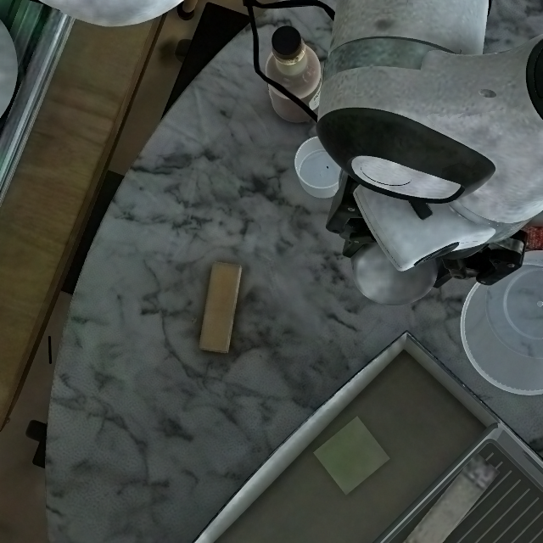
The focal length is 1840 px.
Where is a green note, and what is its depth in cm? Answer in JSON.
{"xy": [349, 448], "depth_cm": 156.6}
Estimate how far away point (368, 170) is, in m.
1.132
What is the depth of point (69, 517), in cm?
157.7
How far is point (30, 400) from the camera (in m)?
2.349
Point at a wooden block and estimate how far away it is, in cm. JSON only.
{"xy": [221, 278], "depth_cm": 158.6}
